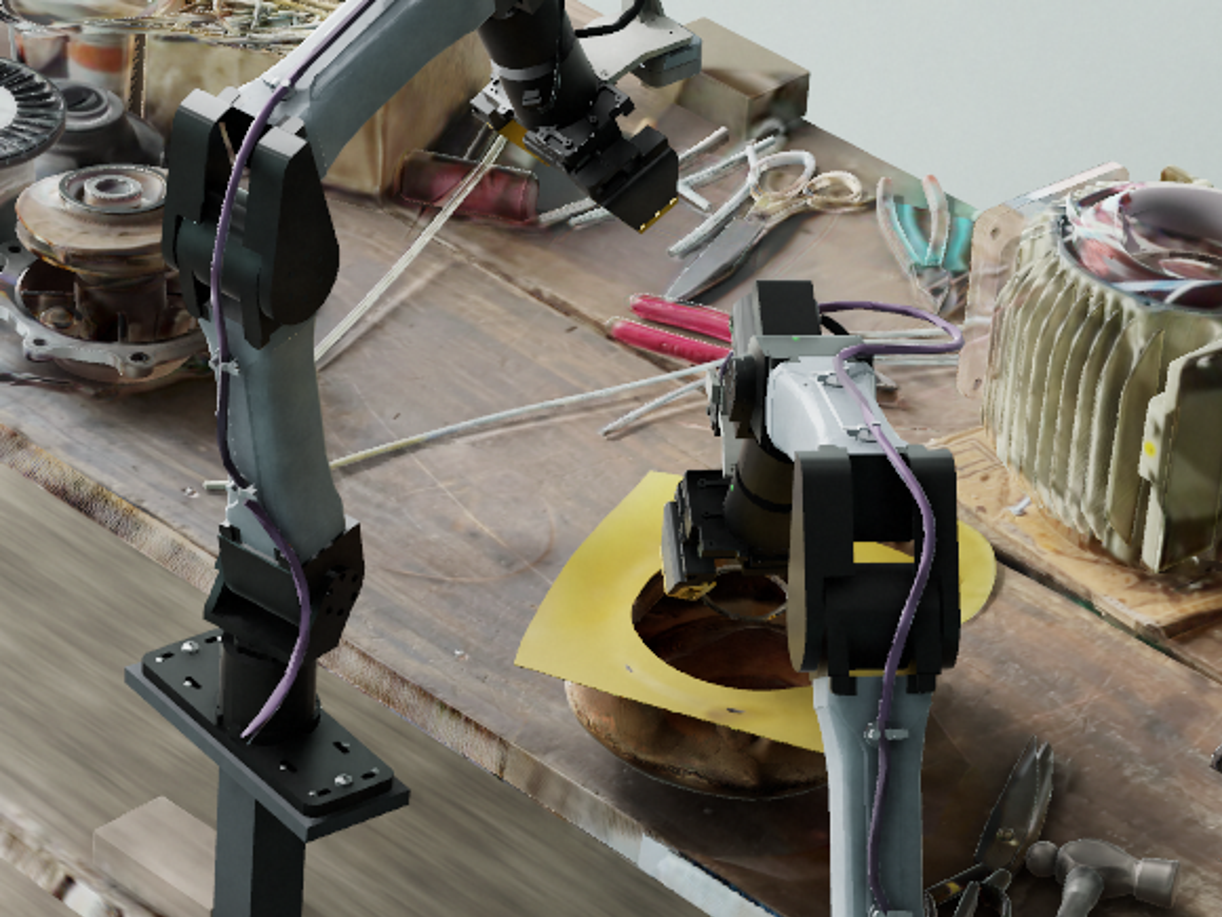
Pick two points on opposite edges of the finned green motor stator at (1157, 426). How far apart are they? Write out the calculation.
Physical span ≈ 27.5 cm
Endpoints: (1134, 568), (1199, 179)
Span in pixels = √((1199 − 1134)² + (568 − 179)²) = 394 px
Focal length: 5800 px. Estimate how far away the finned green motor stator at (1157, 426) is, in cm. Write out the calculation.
Distance from the camera = focal length × physical span / span in pixels = 5800 × 27.5 / 394 = 404.8 cm
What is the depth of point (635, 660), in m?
3.686
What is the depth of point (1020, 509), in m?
4.070
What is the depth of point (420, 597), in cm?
391.9
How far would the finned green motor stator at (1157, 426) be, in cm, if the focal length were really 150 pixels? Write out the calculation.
Distance from the camera = focal length × physical span / span in pixels = 150 × 27.5 / 394 = 10.5 cm
